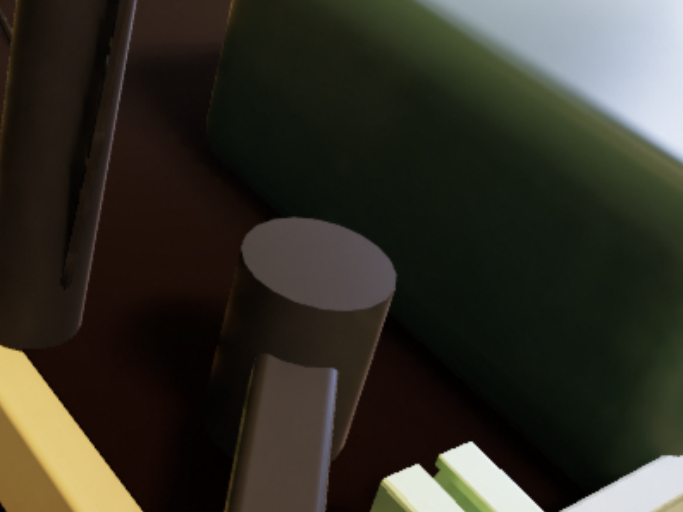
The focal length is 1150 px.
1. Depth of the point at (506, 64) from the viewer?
39.5cm.
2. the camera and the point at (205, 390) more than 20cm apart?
Yes.
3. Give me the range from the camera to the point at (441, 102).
40.6cm.
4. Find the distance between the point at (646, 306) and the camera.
35.7cm.
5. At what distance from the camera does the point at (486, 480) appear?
34.3cm.
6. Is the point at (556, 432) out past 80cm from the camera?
No.
